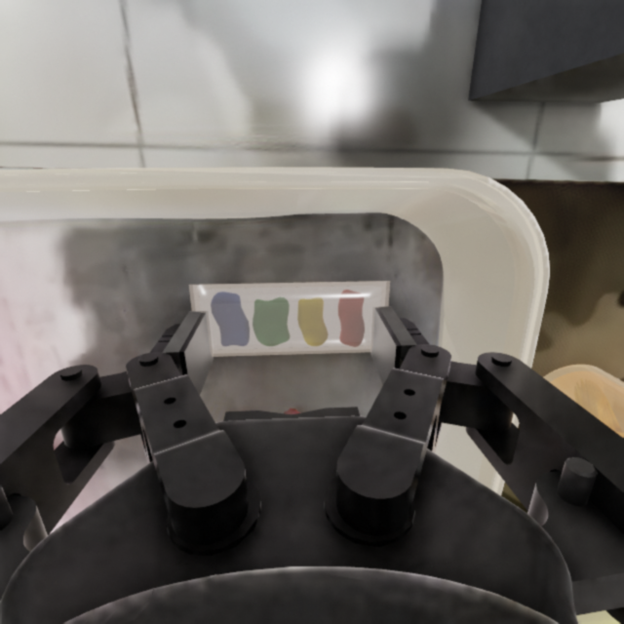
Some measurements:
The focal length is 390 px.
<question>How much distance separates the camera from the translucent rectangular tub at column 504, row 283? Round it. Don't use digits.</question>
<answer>fourteen centimetres</answer>
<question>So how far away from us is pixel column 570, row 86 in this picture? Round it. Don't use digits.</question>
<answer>thirty-one centimetres</answer>
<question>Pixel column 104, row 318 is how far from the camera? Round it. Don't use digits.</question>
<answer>fifteen centimetres</answer>
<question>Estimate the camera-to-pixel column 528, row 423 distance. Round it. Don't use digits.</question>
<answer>nine centimetres</answer>
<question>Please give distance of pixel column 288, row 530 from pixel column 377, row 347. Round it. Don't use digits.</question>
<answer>nine centimetres</answer>
